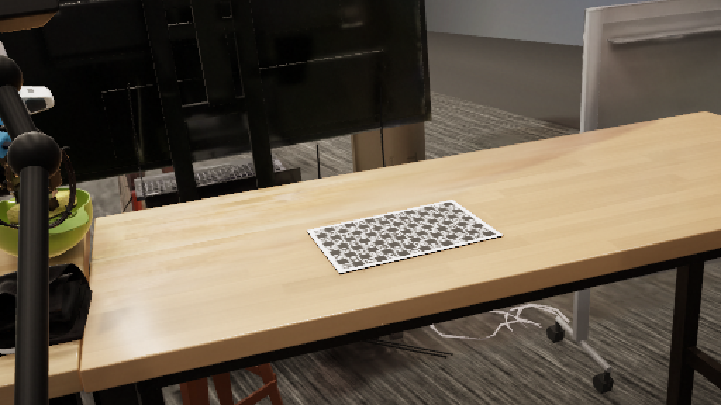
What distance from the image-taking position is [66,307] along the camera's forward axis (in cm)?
111.5

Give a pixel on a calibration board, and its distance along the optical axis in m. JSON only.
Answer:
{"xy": [434, 231], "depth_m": 1.329}

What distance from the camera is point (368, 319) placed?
1107mm

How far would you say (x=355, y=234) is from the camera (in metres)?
1.346

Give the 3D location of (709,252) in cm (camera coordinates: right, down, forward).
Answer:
(61.3, 8.8, 131.1)

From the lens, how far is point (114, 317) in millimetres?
1136

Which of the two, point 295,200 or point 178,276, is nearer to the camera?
point 178,276

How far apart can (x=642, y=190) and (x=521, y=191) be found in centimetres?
22.8

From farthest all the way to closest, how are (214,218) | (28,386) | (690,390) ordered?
(690,390) → (214,218) → (28,386)

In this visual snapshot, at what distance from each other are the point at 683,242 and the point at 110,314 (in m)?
0.931

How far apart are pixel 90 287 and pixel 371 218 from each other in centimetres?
51.0

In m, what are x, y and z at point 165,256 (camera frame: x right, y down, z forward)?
(-0.349, 0.097, 1.331)

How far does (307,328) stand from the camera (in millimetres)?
1082

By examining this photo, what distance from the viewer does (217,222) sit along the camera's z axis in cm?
146.2

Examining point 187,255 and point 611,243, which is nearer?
point 611,243

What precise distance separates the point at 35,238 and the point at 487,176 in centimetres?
114.2

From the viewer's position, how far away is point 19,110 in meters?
0.626

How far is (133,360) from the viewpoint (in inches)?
40.14
